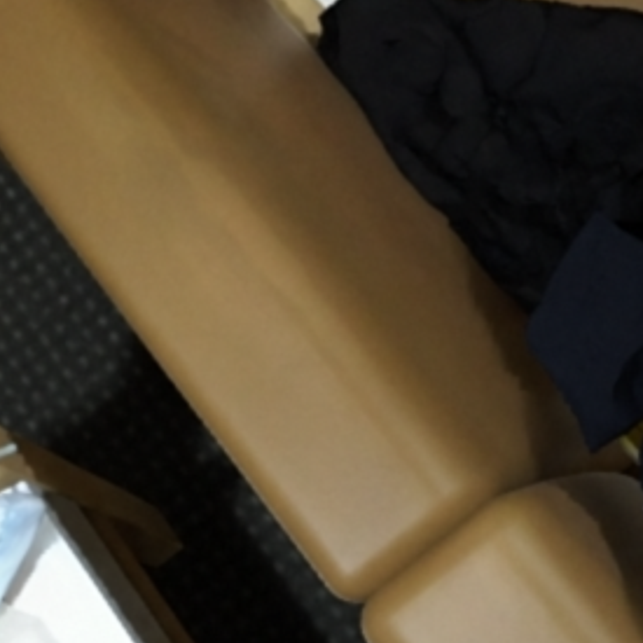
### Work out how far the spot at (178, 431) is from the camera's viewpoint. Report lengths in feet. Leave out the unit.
7.0

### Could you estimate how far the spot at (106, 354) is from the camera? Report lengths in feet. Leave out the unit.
7.1

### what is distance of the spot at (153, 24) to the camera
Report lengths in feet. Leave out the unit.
4.5

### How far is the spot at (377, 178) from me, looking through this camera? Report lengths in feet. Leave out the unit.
4.8

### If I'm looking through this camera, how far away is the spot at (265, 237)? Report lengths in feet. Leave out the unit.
4.2

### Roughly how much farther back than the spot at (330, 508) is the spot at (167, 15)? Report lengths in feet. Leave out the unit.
0.6

